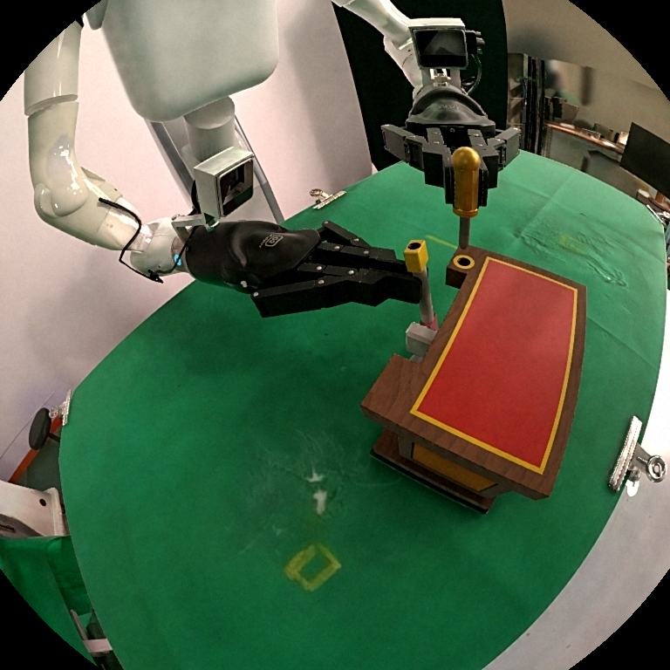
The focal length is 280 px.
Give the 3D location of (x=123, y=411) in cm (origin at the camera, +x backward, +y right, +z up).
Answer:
(-29.2, -28.2, -10.2)

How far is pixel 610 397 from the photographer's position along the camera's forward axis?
16.9 centimetres

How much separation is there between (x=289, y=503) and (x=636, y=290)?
0.48 meters

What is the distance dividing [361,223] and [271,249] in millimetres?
233

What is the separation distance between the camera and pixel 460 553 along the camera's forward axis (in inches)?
5.62

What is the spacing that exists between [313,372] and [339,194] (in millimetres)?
374

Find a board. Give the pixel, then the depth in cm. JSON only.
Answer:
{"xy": [488, 338], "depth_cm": 11.8}

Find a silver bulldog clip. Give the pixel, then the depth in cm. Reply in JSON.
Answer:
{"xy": [630, 443], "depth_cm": 13.4}

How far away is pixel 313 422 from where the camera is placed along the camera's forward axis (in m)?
0.23

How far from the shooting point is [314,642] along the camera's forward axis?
0.383 ft

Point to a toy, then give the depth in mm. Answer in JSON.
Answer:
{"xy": [428, 317], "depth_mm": 202}

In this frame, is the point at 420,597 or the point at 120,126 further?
the point at 120,126

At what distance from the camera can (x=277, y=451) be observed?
0.23 m

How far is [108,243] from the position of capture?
12.29 inches

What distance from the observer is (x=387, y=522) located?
171 millimetres

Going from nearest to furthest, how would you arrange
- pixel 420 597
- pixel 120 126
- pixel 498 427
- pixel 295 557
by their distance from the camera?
pixel 498 427, pixel 420 597, pixel 295 557, pixel 120 126

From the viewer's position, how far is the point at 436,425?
0.10 metres

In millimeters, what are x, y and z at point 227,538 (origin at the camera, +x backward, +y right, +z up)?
(-182, -91, -172)

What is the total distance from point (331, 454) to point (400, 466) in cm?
6.0

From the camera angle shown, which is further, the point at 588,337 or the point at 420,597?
the point at 588,337
